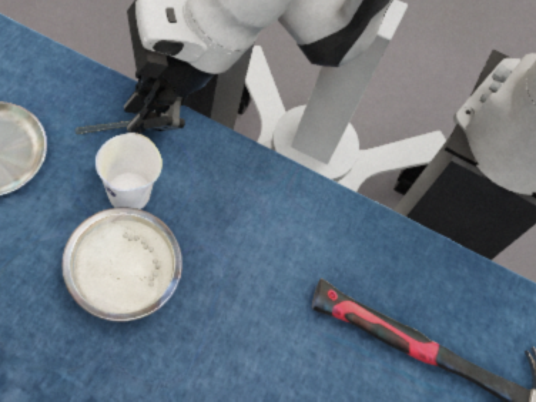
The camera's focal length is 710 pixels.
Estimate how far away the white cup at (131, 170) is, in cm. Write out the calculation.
Real size ≈ 9.4 cm
Edge pixels: (116, 135), (146, 203)
Size in the image = √((146 − 116)² + (203 − 135)²) = 74 px
Distance = focal length × real size / size in the image = 710 × 9.4 / 74 = 90.2 cm
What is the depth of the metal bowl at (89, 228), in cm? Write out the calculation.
Real size ≈ 13.6 cm
Edge pixels: (80, 306), (163, 222)
Size in the image = √((163 − 80)² + (306 − 222)²) = 118 px
Distance = focal length × real size / size in the image = 710 × 13.6 / 118 = 81.8 cm
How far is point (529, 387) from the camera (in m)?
0.813
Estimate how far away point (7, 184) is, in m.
0.888
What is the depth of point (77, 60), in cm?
99.7
